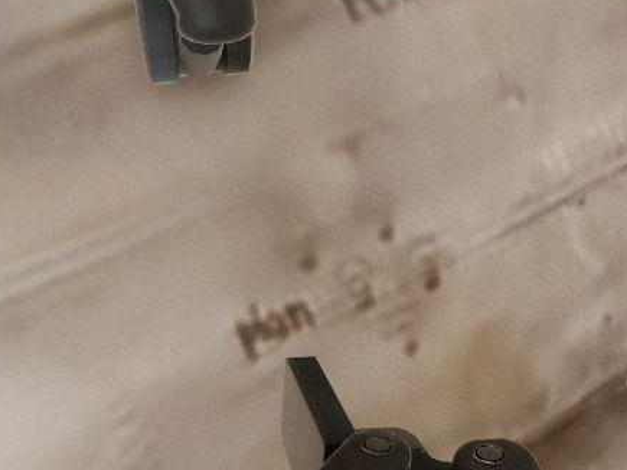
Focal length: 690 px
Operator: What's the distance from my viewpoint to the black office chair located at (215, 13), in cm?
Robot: Approximately 26cm
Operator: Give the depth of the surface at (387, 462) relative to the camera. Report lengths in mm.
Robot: Approximately 106mm
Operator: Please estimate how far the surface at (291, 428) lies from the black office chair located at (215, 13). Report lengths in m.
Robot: Approximately 0.18m
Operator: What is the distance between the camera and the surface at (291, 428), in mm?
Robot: Approximately 144mm
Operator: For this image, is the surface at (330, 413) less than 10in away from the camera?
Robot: Yes
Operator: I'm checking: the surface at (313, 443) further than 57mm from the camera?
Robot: Yes
